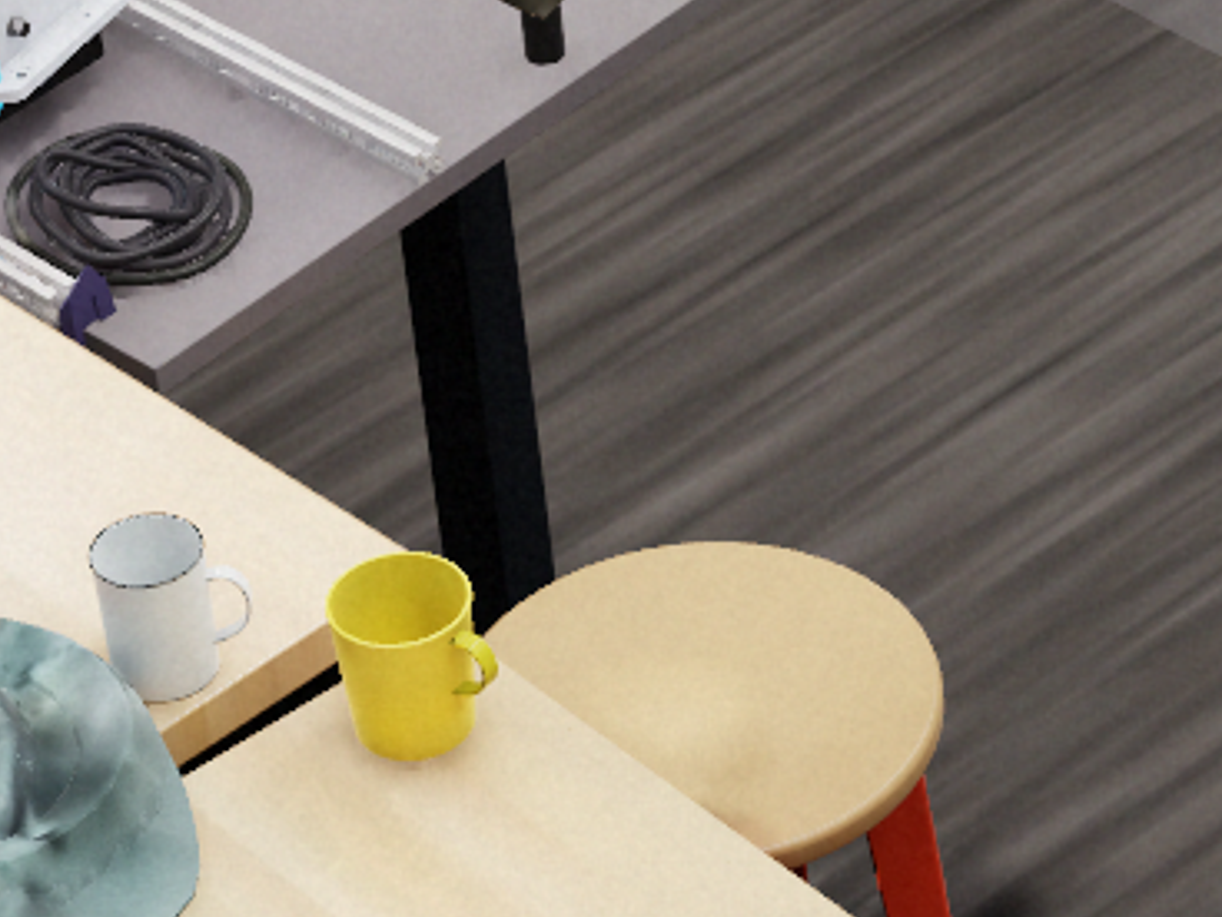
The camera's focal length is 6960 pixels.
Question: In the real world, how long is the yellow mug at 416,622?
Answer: 0.13 m

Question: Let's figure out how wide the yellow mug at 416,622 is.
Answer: 0.09 m

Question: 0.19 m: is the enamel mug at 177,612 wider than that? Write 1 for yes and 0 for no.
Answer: 0

